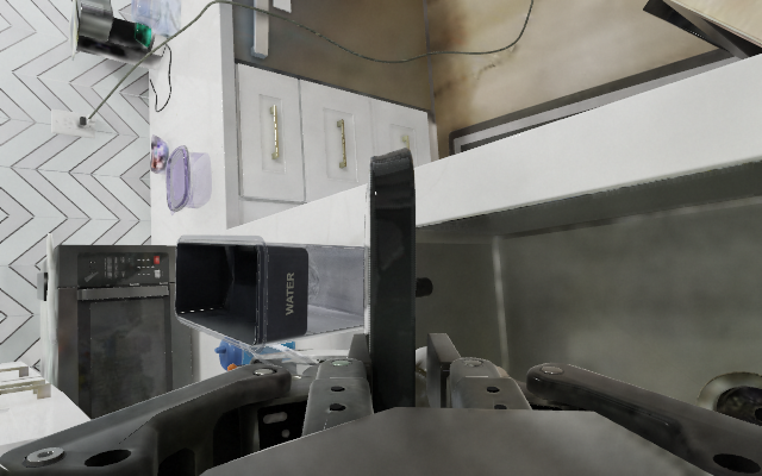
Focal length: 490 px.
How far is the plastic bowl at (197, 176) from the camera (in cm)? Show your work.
Real size ≈ 15.3 cm
Edges: (195, 208), (201, 152)
Apparent size = sqrt((201 - 195)^2 + (208 - 152)^2) = 56 px
Distance = focal length * real size / apparent size = 490 * 15.3 / 56 = 133.9 cm
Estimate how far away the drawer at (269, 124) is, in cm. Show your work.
Real size ≈ 37.0 cm
Edges: (267, 71), (272, 199)
Apparent size = sqrt((272 - 267)^2 + (199 - 71)^2) = 128 px
Distance = focal length * real size / apparent size = 490 * 37.0 / 128 = 141.6 cm
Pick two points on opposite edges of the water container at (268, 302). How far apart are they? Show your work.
Real size ≈ 11.9 cm
Edges: (267, 346), (270, 241)
Apparent size = sqrt((270 - 267)^2 + (346 - 241)^2) = 105 px
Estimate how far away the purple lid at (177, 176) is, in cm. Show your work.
Real size ≈ 17.5 cm
Edges: (177, 147), (177, 211)
Apparent size = 211 - 147 = 64 px
Distance = focal length * real size / apparent size = 490 * 17.5 / 64 = 134.0 cm
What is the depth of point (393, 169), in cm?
13.7
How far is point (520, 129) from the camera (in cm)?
163.6
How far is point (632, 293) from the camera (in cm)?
70.3
